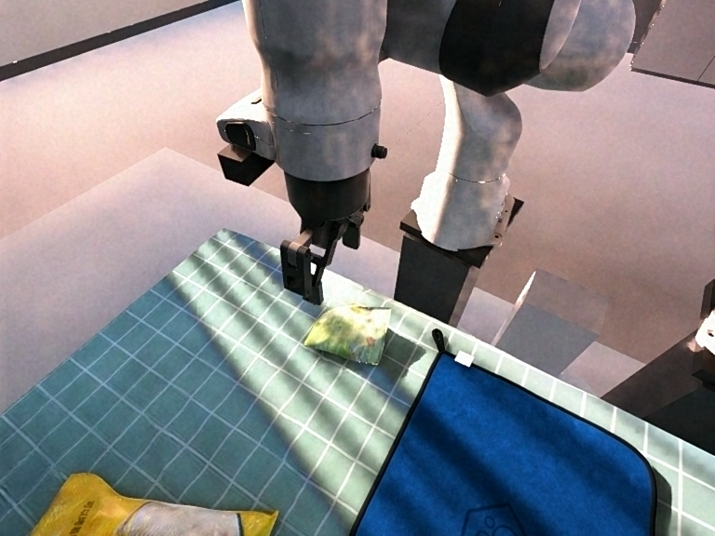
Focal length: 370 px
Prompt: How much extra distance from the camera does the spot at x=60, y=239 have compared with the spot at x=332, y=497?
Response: 118.0 centimeters.

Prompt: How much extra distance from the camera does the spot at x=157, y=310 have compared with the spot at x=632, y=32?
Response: 20.0 centimeters.

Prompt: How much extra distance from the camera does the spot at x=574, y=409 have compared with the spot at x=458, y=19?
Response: 27.8 centimeters.

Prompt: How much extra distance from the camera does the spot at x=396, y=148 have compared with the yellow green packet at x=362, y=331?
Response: 156.8 centimeters.

